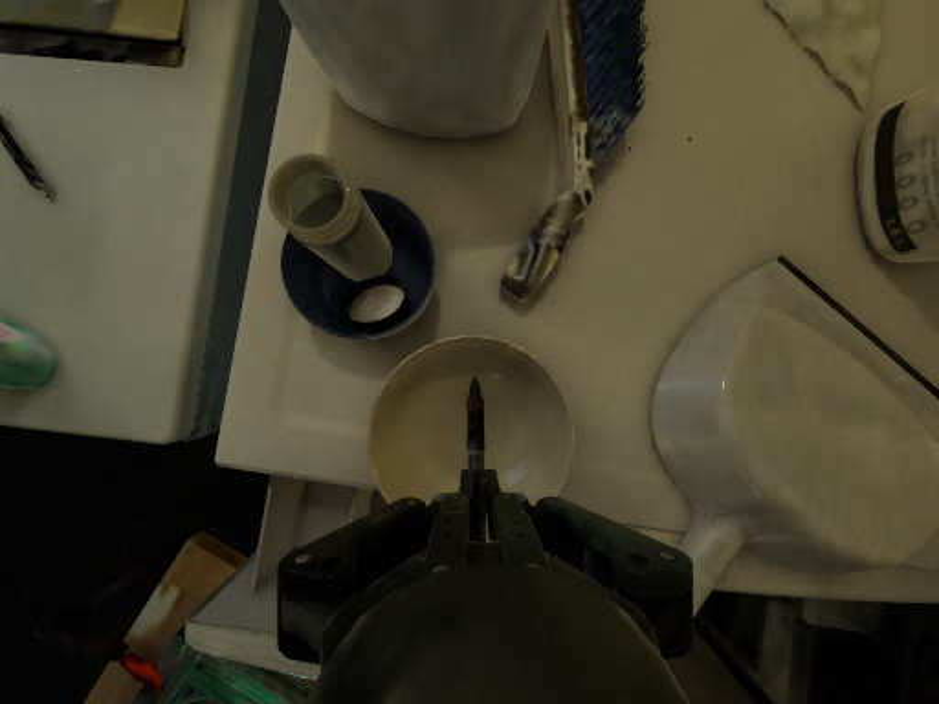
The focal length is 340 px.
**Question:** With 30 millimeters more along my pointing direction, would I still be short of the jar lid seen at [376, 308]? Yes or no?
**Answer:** yes

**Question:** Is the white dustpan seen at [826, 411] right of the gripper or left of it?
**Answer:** right

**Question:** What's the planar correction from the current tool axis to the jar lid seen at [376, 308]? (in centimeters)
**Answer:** 7.7 centimeters to the left, 11.1 centimeters up

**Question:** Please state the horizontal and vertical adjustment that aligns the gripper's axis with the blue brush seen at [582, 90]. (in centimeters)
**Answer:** 8.3 centimeters to the right, 28.1 centimeters up

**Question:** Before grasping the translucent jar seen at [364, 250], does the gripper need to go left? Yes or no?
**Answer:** yes

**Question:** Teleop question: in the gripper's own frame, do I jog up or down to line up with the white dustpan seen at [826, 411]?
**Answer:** up

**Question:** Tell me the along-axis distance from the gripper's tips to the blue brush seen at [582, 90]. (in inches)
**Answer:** 2.7 inches

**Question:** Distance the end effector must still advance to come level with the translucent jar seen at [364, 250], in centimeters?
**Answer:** 2.8 centimeters

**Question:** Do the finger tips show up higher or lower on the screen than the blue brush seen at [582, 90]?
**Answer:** lower

